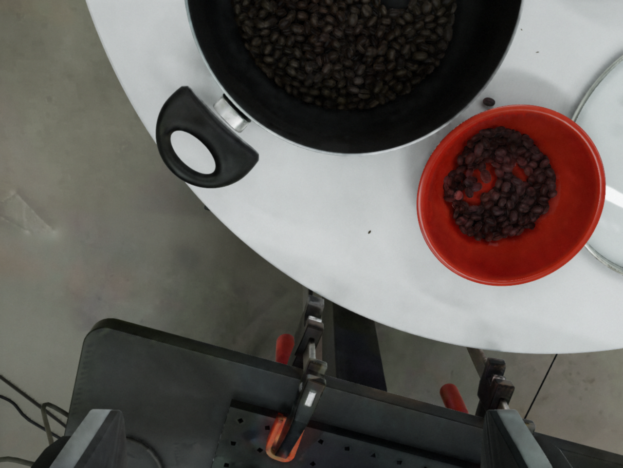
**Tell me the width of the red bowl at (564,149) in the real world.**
About 16.3 centimeters.

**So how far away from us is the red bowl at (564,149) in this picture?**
About 56.6 centimeters.

